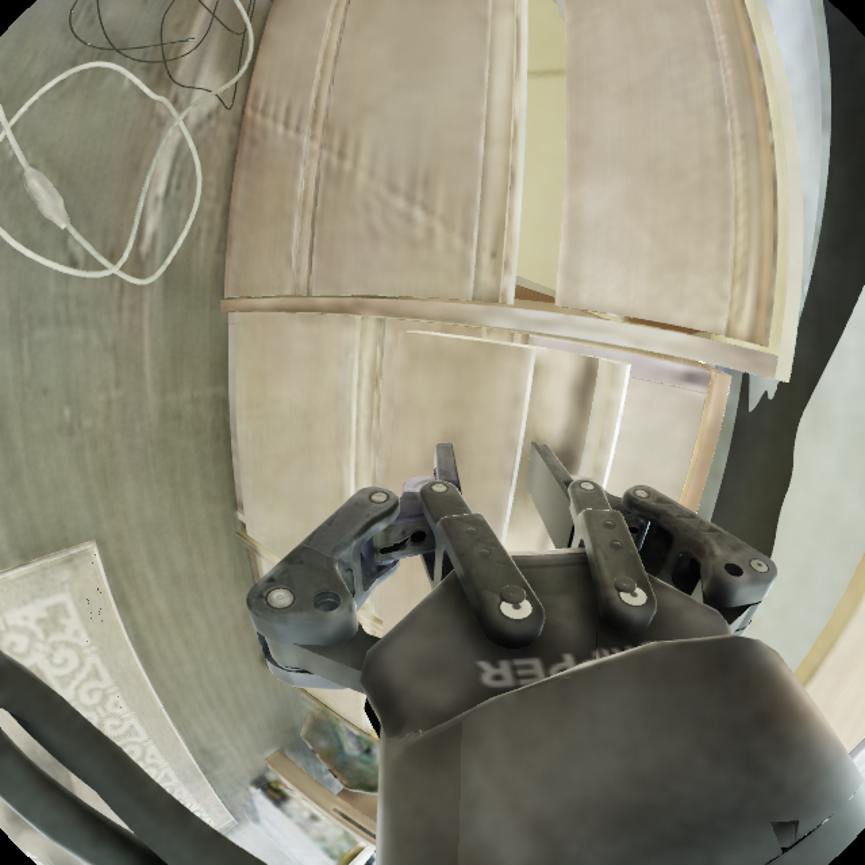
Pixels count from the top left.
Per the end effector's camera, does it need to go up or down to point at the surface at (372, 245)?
Up
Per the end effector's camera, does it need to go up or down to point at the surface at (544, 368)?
Up
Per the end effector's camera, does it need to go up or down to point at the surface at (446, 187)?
Up
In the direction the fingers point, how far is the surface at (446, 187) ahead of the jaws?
252 millimetres
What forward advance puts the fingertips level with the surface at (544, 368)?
6 millimetres
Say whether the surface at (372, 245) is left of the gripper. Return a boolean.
True
